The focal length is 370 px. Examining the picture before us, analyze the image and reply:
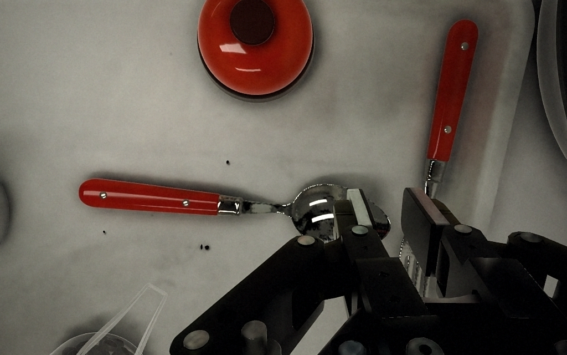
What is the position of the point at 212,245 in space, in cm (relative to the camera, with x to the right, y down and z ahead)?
(-4.6, 4.5, 24.2)

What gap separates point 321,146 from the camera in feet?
0.777

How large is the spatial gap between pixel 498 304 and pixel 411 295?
0.73 inches

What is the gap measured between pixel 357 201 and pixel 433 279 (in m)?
0.132

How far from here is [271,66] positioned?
197 millimetres

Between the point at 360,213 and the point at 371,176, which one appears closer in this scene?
the point at 360,213

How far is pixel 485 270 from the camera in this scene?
0.305 ft

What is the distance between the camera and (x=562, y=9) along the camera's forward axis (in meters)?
0.179

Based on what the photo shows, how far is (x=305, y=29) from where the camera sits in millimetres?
198

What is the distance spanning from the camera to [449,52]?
0.224m

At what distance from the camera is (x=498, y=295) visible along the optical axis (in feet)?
0.275

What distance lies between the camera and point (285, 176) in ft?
0.782

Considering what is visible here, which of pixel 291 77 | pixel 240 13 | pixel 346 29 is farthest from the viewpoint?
pixel 346 29

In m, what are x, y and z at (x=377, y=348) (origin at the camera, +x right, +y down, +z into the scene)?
(0.020, 0.036, 0.076)

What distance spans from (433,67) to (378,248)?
16.5 centimetres

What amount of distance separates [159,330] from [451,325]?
215 millimetres

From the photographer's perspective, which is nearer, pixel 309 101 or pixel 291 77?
pixel 291 77
